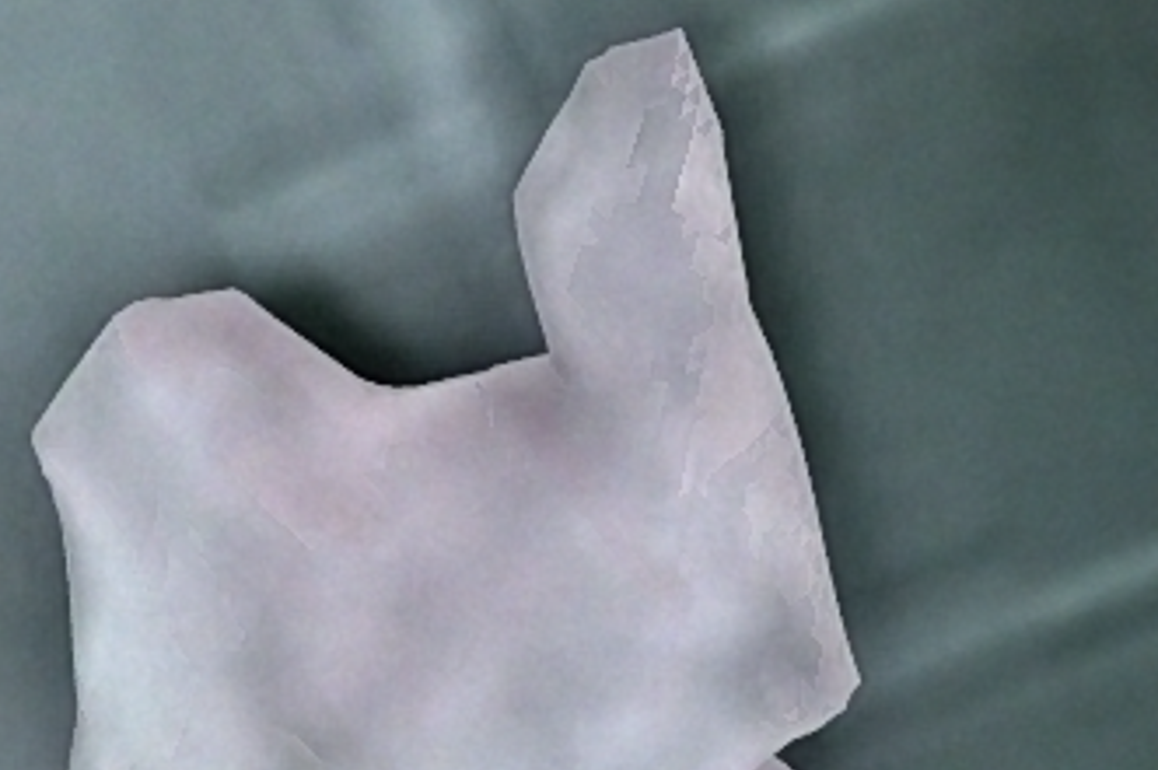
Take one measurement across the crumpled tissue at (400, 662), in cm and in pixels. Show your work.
Real size ≈ 4.3 cm
Edge pixels: (74, 746), (825, 554)
Size in pixels = √((825 − 74)² + (746 − 554)²) = 775 px
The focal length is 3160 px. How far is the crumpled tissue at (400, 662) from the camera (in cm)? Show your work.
Distance from the camera = focal length × real size ÷ size in pixels = 3160 × 4.3 ÷ 775 = 17.5 cm
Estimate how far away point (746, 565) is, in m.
0.172
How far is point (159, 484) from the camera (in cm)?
17.2
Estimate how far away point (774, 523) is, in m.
0.174
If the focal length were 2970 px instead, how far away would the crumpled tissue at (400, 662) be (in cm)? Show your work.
Distance from the camera = focal length × real size ÷ size in pixels = 2970 × 4.3 ÷ 775 = 16.5 cm
